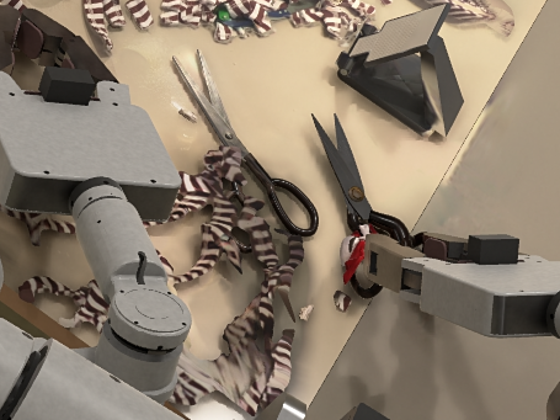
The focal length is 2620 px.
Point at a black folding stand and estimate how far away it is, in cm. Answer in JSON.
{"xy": [395, 63], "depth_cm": 261.5}
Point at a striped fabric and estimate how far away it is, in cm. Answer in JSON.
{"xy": [468, 3], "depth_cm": 271.2}
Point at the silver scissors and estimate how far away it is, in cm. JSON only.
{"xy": [224, 131], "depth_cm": 247.7}
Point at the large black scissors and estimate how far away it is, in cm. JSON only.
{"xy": [347, 170], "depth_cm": 251.0}
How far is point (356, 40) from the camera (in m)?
2.609
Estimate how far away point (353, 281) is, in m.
2.453
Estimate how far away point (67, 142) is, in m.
2.219
